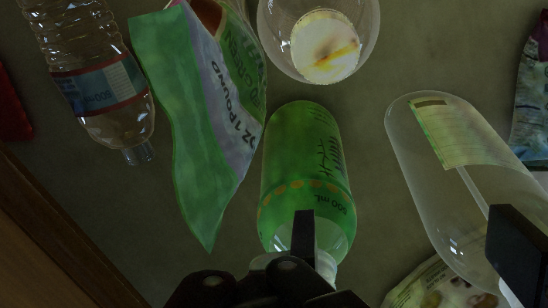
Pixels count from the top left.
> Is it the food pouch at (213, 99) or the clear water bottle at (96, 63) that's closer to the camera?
food pouch
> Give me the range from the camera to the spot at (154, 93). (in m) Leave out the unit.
0.188
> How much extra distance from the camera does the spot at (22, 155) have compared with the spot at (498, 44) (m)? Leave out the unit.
0.063
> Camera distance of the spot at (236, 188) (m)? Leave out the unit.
0.255
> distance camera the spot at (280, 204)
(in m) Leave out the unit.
0.277
